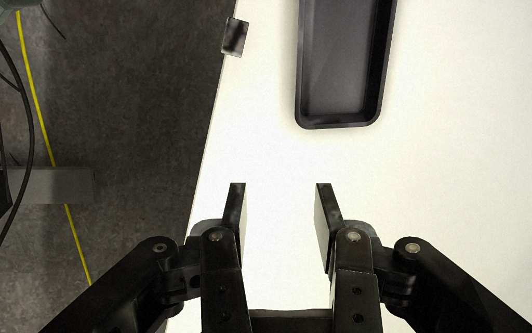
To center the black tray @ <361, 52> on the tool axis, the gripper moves 11.9 cm right and 1.6 cm up.
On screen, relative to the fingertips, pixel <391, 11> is higher.
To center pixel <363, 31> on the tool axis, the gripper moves 12.0 cm right and 4.1 cm up.
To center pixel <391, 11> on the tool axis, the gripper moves 14.4 cm right and 6.6 cm up.
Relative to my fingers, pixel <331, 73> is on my right.
